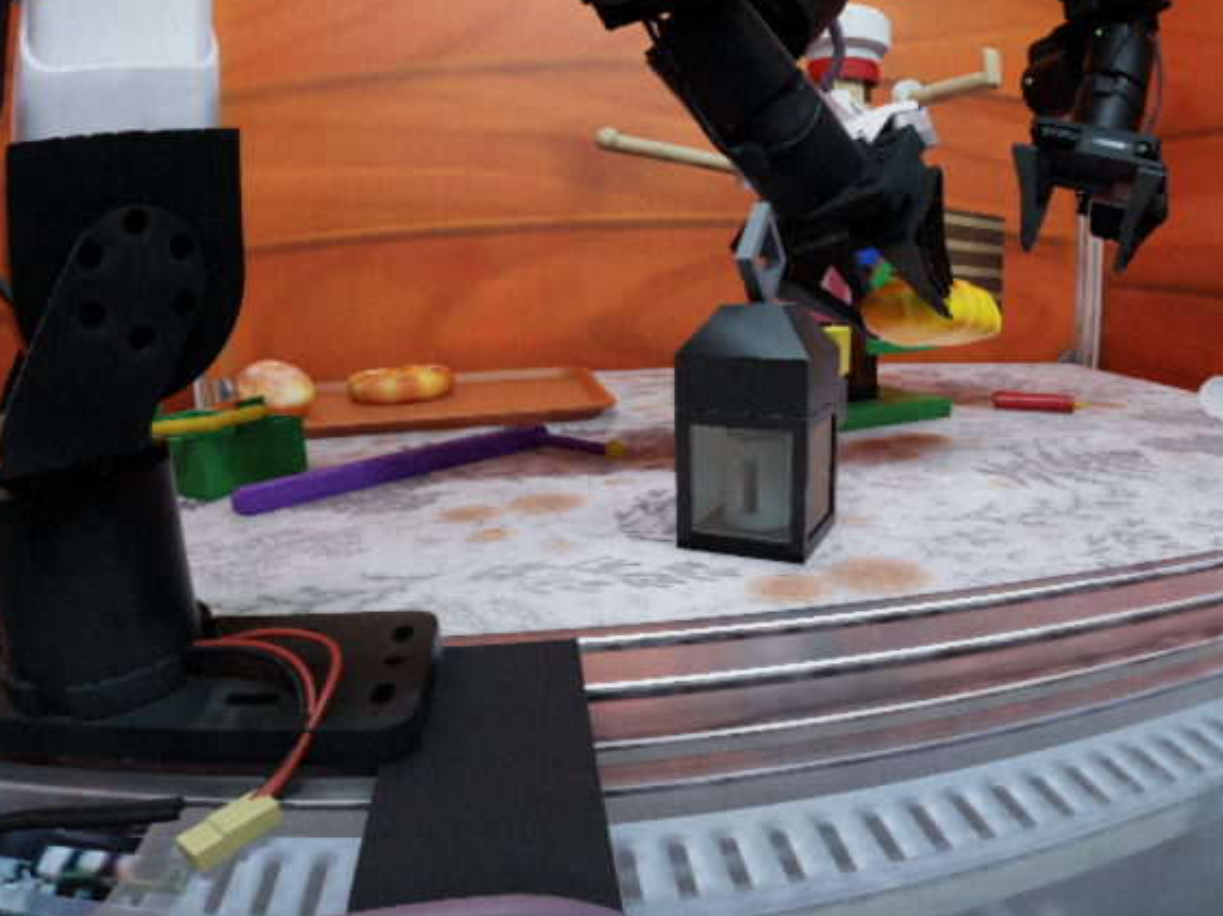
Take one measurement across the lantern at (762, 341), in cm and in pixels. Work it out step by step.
Real span ≈ 14.5 cm
Endpoints: (750, 559), (770, 209)
Span in the image = sqrt((770 - 750)^2 + (559 - 209)^2) = 351 px
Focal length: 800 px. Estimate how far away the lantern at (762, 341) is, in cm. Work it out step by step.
Depth = focal length * real span / span in the image = 800 * 14.5 / 351 = 33.0 cm
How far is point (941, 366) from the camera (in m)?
0.984
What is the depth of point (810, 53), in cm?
56.1
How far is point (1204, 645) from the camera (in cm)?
22.7
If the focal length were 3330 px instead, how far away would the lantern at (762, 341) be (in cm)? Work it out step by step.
Depth = focal length * real span / span in the image = 3330 * 14.5 / 351 = 137.6 cm
